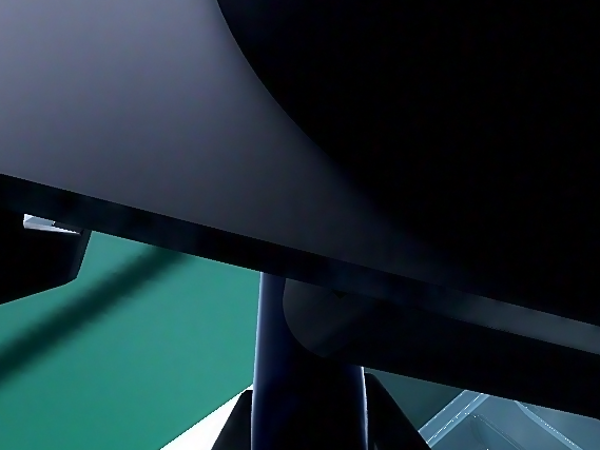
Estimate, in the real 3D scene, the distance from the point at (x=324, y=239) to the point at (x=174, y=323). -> ~38.9 cm
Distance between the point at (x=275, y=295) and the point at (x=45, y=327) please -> ~44.6 cm
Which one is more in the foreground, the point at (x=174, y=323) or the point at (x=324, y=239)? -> the point at (x=324, y=239)
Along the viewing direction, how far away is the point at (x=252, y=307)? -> ~39.3 cm
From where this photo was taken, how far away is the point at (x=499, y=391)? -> ~7.3 cm
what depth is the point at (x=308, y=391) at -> ~8.6 cm
